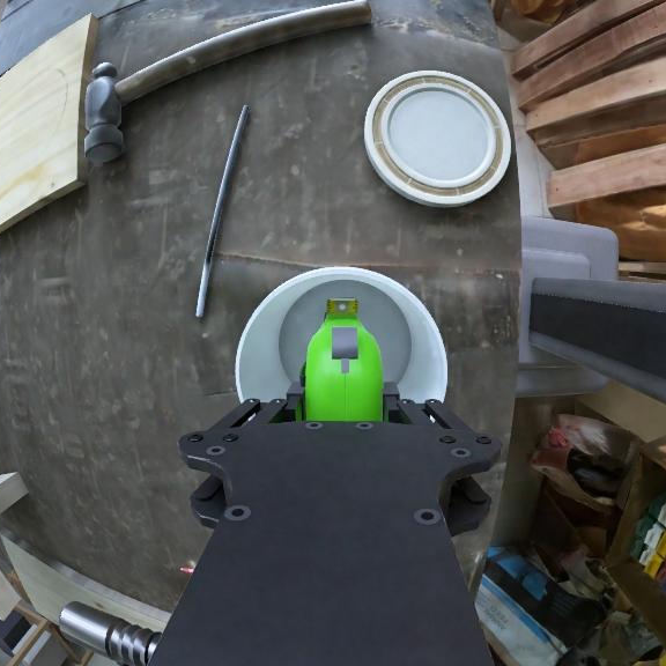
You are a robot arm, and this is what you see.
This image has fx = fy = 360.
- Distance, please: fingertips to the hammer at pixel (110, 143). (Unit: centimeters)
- 26.8cm
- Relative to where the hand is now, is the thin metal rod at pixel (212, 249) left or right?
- Left
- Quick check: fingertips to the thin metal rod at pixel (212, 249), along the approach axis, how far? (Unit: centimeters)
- 10.4cm
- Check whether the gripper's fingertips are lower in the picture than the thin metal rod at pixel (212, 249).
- Yes
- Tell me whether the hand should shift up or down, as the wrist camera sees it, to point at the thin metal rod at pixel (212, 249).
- Up
